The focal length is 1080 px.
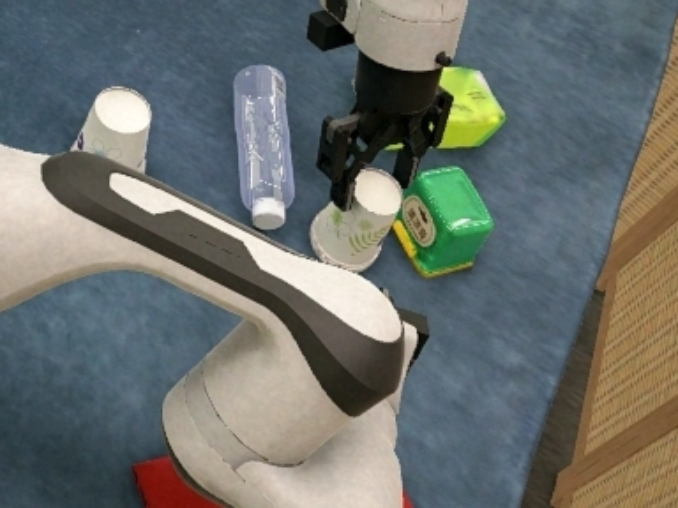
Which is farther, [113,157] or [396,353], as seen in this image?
[113,157]

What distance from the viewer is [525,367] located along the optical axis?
111.6 centimetres

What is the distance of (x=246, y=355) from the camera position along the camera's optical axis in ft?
2.225

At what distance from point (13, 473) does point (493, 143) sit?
66.5cm

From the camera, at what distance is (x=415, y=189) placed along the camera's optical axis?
43.56 inches

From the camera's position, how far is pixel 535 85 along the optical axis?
52.77 inches

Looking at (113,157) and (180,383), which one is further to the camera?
(113,157)

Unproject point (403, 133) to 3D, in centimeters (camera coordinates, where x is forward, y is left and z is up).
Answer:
(100.0, -5.9, 11.1)

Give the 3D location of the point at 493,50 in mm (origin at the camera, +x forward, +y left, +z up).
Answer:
(1346, -191, 252)

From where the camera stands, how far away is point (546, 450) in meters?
1.988

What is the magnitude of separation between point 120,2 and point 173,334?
402mm

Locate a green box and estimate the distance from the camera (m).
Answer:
[449, 224], 1.083 m

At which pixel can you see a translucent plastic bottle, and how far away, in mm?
(255, 96), 1105 mm

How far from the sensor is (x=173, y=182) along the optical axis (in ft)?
3.541

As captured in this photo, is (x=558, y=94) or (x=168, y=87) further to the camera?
(x=558, y=94)

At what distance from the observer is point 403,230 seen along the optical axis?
3.708 feet

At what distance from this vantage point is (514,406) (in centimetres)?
108.7

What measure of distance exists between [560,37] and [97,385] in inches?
30.80

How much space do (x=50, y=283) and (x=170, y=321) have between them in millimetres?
381

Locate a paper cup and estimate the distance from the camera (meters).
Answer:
[371, 200], 1.037 meters
